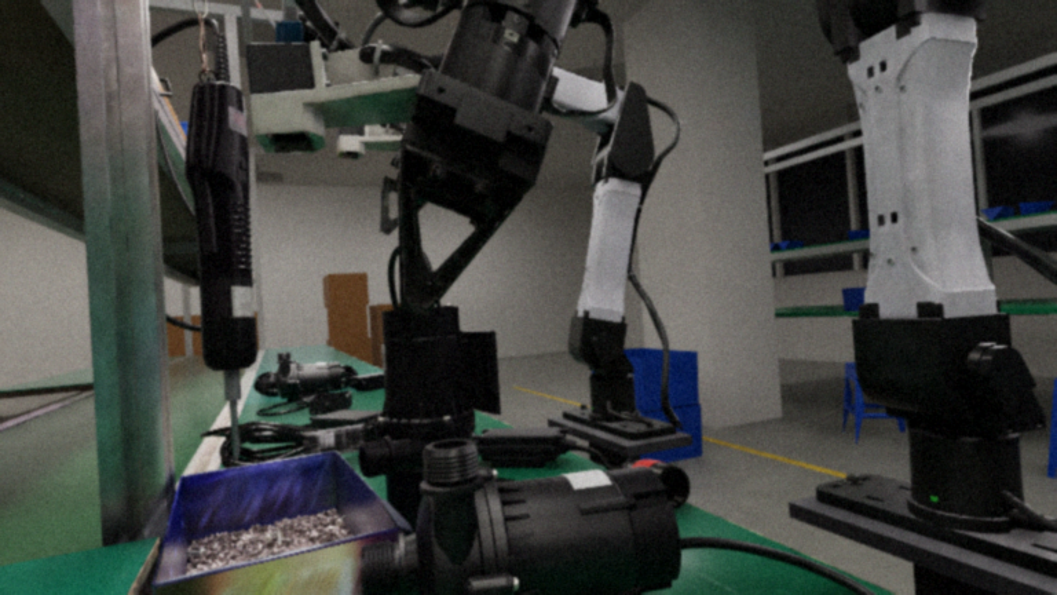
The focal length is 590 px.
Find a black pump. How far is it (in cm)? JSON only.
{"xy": [315, 378], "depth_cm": 128.0}
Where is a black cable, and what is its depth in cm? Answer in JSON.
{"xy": [708, 543], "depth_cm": 34.0}
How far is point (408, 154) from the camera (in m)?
0.284
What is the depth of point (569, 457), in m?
0.683
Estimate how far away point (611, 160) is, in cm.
80.0
